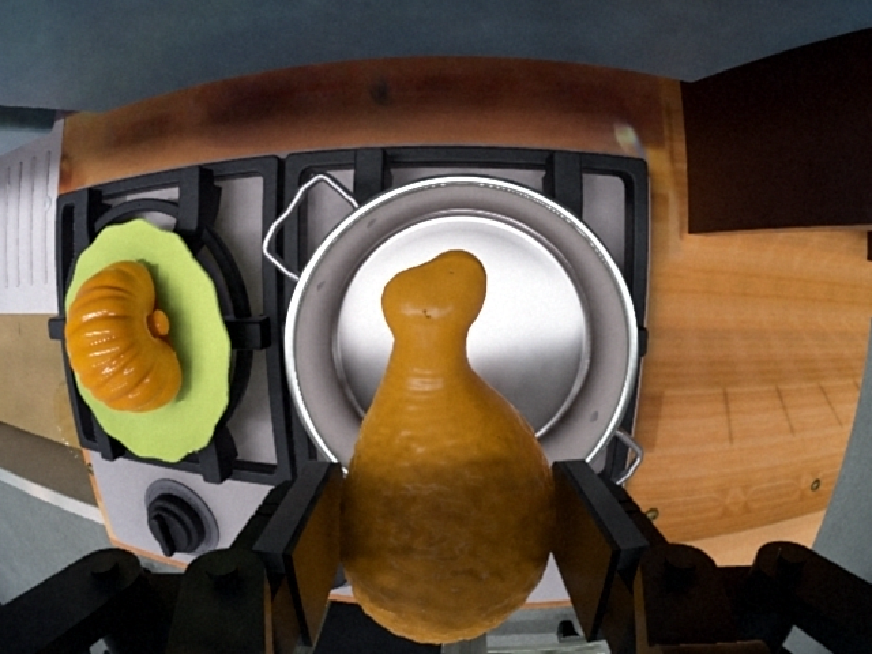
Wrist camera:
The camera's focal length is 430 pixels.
- Looking down the gripper's axis, how far ahead of the tips is the knob at (180, 504)?
[A] 3.6 inches
[B] 6.6 inches
[C] 2.0 inches
[D] 1.1 inches
- [A]
- Compute the x-y correction (tool frame, no approach) needed to point the gripper at the knob at (180, 504).
[A] right 5.5 inches, then down 2.7 inches
[B] left 5.5 inches, then up 2.7 inches
[C] left 5.5 inches, then down 2.7 inches
[D] right 5.5 inches, then up 2.7 inches
- [C]
- left or right of the gripper, the orange pumpkin at (127, 378)?
[A] right
[B] left
- [B]
- Which vertical adjustment, up or down in the camera picture, aims the jaws straight at the orange pumpkin at (127, 378)?
[A] down
[B] up
- [B]
- How deep is the orange pumpkin at (127, 378) relative to the fingertips, in the gripper's pointing direction?
[A] 1.7 inches
[B] 0.9 inches
- [A]
